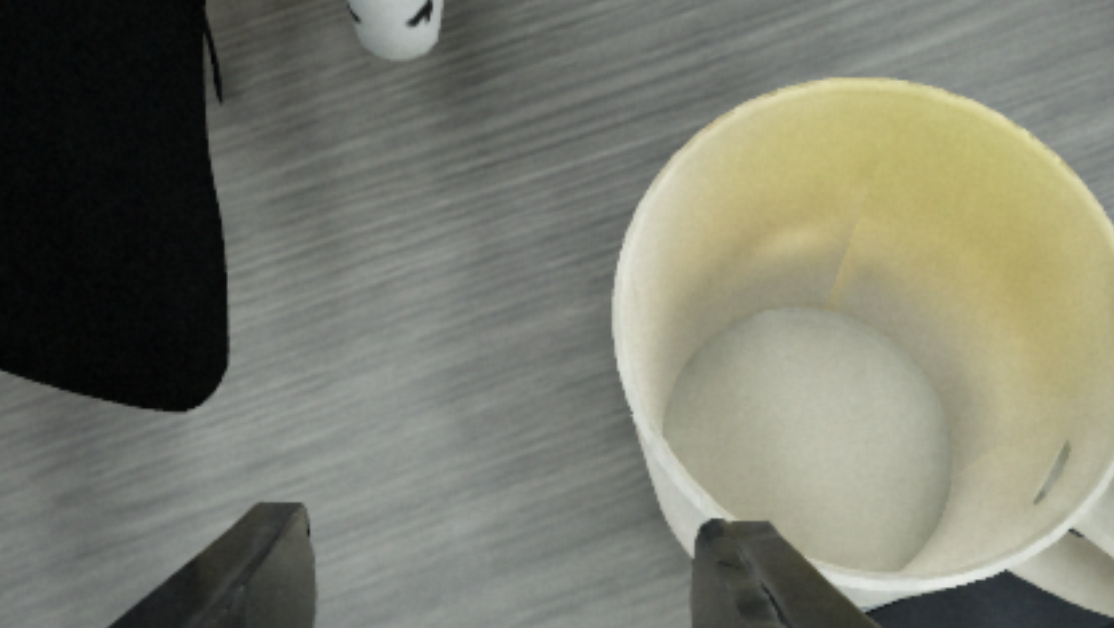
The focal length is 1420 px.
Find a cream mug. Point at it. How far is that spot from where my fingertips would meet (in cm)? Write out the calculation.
Where the fingertips would meet: at (526, 491), depth ≈ 11.2 cm
Cream mug: at (939, 436), depth ≈ 30.7 cm
Forward = object depth − fingertip depth = 30.7 − 11.2 = 19.5 cm
Right of the fingertips ≈ 8.2 cm
Down from the fingertips ≈ 4.1 cm
Total distance = √(forward² + right² + down²) = √(19.5² + 8.2² + 4.1²) = 21.5 cm
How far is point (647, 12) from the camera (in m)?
0.358
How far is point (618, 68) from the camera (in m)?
0.352
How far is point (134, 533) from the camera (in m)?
0.308
